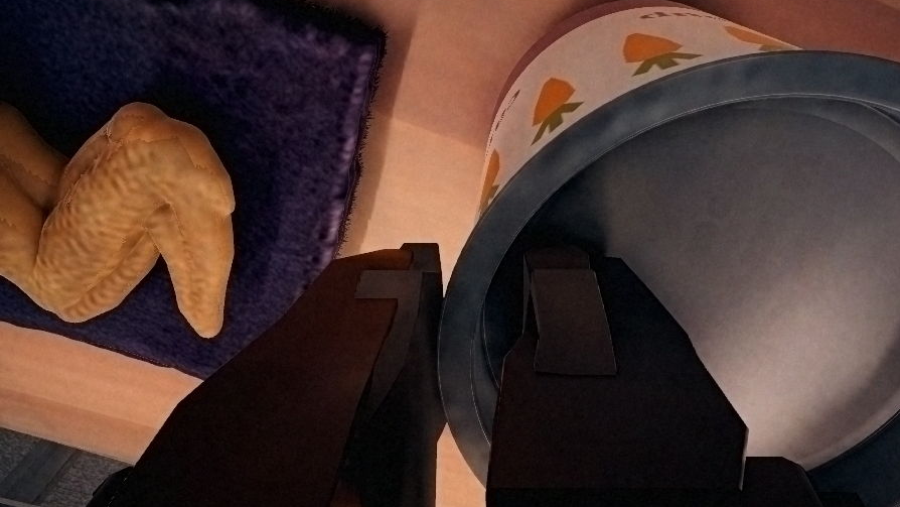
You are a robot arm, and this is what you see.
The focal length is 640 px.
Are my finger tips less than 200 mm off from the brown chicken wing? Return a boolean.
true
